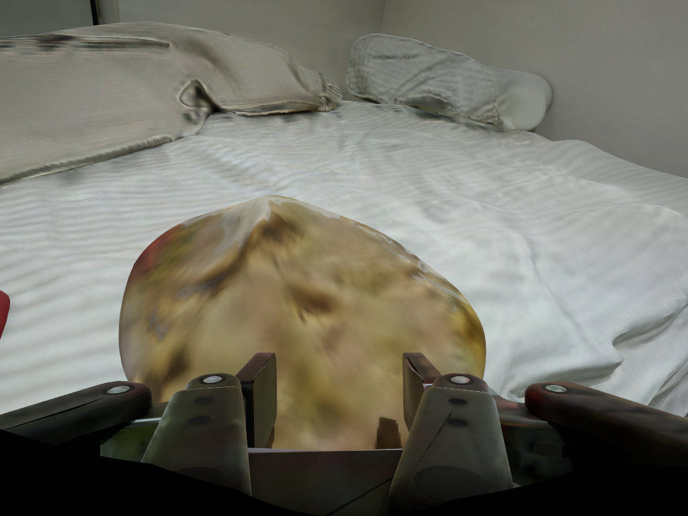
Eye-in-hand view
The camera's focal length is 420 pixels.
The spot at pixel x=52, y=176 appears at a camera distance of 49 cm.
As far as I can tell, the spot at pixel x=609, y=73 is 119 cm from the camera.
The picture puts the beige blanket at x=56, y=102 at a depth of 64 cm.
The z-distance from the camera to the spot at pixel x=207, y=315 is 16 cm.
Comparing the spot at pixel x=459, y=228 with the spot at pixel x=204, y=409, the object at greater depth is the spot at pixel x=459, y=228.
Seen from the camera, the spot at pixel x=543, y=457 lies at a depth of 8 cm.
